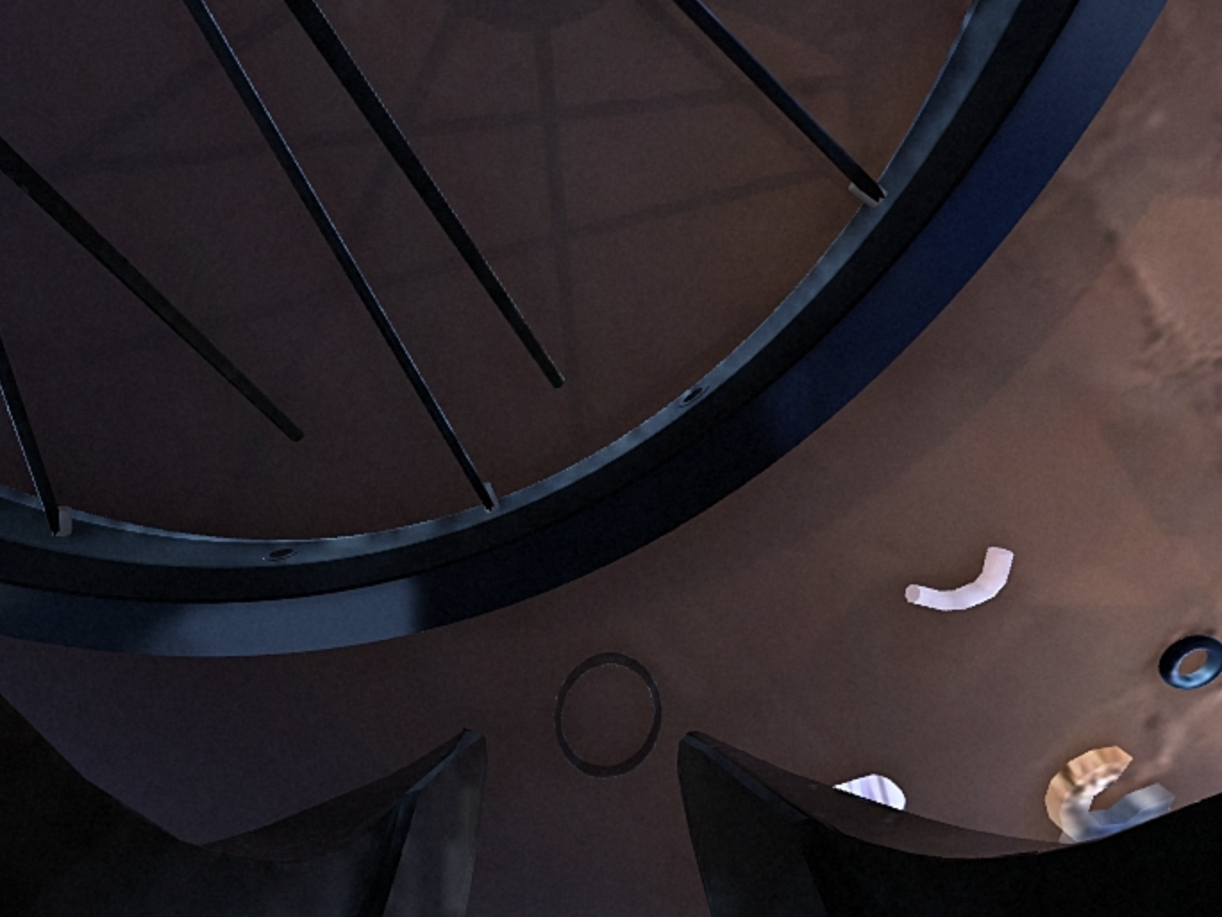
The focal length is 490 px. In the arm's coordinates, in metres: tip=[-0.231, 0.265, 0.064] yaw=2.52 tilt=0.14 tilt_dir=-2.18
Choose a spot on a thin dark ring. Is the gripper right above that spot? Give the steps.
Thin dark ring: at (581, 669)
Where the gripper would land: (577, 699)
Error right in the image ≈ 0.001 m
Error up in the image ≈ 0.011 m
Image right, in the arm's axes = (cos(yaw), sin(yaw)) = (cos(2.52), sin(2.52)) = (-0.813, 0.582)
Image up, in the arm's axes = (-sin(yaw), cos(yaw)) = (-0.582, -0.813)
Move = error right × image right + error up × image up = 0.001 × (-0.813, 0.582) + 0.011 × (-0.582, -0.813) = (-0.007, -0.008) m
New position = tip + move = (-0.231, 0.265) + (-0.007, -0.008) = (-0.238, 0.257) m
Distance to move = √((-0.007)² + (-0.008)²) = 0.011 m
Lined up (within 0.02 m)? 0.011 < 0.02, so yes
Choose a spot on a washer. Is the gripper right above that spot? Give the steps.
Washer: at (1205, 678)
Where the gripper would land: (577, 699)
Error right in the image ≈ 0.147 m
Error up in the image ≈ 0.008 m
Image right, in the arm's axes = (cos(yaw), sin(yaw)) = (cos(2.52), sin(2.52)) = (-0.813, 0.582)
Image up, in the arm's axes = (-sin(yaw), cos(yaw)) = (-0.582, -0.813)
Move = error right × image right + error up × image up = 0.147 × (-0.813, 0.582) + 0.008 × (-0.582, -0.813) = (-0.124, 0.079) m
New position = tip + move = (-0.231, 0.265) + (-0.124, 0.079) = (-0.355, 0.344) m
Distance to move = √((-0.124)² + 0.079²) = 0.147 m
Lined up (within 0.02 m)? 0.147 ≥ 0.02, so no
